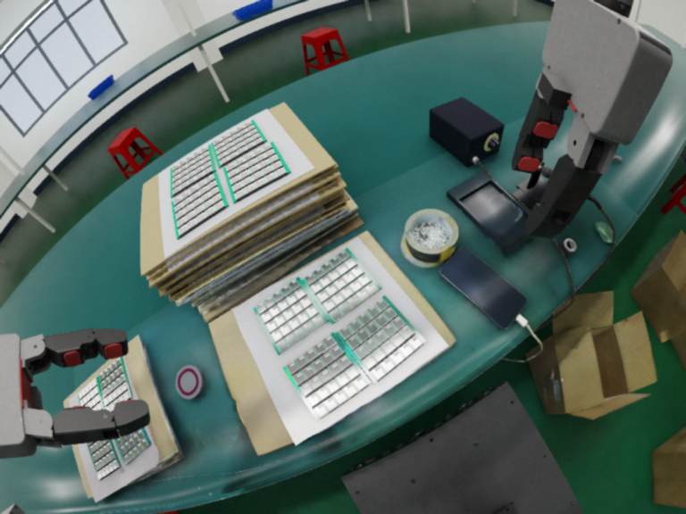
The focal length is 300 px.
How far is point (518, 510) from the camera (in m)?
0.476
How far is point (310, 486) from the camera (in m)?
0.940
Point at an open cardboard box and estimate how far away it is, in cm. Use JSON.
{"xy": [592, 367], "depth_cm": 73.5}
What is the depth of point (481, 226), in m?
0.509
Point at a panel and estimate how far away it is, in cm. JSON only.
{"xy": [262, 166], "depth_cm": 46.7}
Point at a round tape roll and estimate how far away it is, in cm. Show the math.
Location: (435, 222)
Edge pixels: (404, 230), (455, 246)
Size in pixels = sqrt((455 - 404)**2 + (246 - 230)**2) = 53 px
True size ~ 9.3 cm
Distance = focal length * true size / size in pixels = 300 * 9.3 / 53 = 52.6 cm
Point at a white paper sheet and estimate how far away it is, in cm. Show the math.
Location: (269, 371)
Edge pixels: (262, 378), (405, 292)
Size in pixels = sqrt((405 - 262)**2 + (378 - 292)**2) = 167 px
True size ~ 27.9 cm
Distance = focal length * true size / size in pixels = 300 * 27.9 / 167 = 50.1 cm
